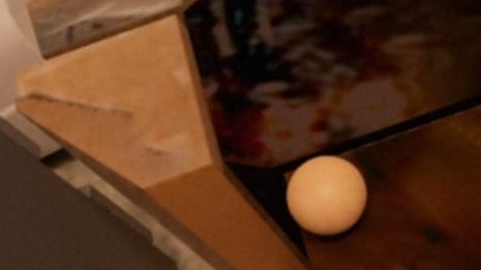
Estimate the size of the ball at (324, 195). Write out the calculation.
Actual size ~ 4.7 cm
Opposite edges: (287, 195), (366, 195)
Size in pixels = 366 - 287 = 79 px
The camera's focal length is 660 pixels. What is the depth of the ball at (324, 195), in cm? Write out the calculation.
Distance from the camera = focal length * actual size / size in pixels = 660 * 4.7 / 79 = 39.3 cm
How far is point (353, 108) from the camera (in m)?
0.446
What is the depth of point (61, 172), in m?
1.143
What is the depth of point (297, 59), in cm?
48.2
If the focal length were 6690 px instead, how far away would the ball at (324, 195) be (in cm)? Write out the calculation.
Distance from the camera = focal length * actual size / size in pixels = 6690 * 4.7 / 79 = 398.0 cm
